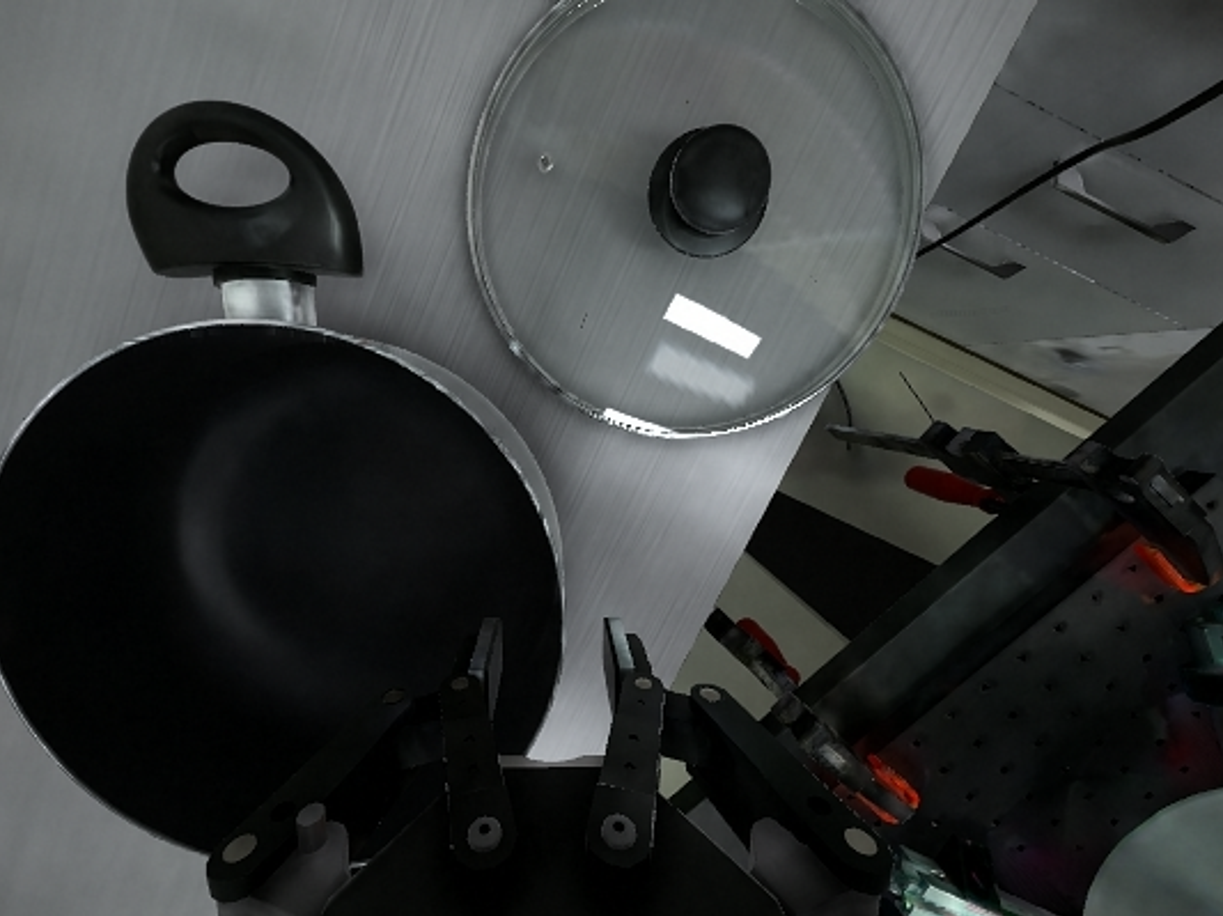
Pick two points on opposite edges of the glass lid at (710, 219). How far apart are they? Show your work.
True span ≈ 24.2 cm
Edge pixels: (468, 219), (924, 219)
Span in the image = 924 - 468 = 456 px
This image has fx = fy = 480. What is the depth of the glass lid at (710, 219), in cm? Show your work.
Depth = focal length · true span / span in the image = 480 · 24.2 / 456 = 25.5 cm
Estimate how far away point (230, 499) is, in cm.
29.5
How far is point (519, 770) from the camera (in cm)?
11.5
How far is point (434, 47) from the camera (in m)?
0.26
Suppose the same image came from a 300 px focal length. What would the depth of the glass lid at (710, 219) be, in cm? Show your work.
Depth = focal length · true span / span in the image = 300 · 24.2 / 456 = 15.9 cm
